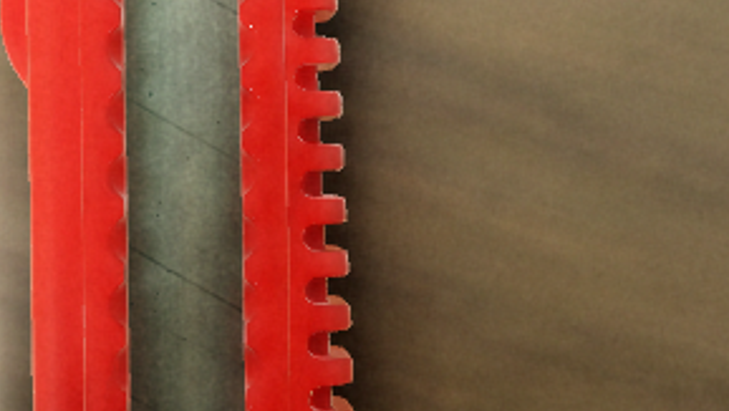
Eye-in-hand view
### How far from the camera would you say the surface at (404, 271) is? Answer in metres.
~0.109 m

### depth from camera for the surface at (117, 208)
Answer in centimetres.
~9.5 cm

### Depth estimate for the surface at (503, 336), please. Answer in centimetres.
~11.0 cm

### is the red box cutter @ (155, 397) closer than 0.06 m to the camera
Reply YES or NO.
NO

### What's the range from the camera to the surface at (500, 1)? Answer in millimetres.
~109 mm

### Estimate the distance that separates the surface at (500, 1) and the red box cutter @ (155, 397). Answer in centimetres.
~4.3 cm

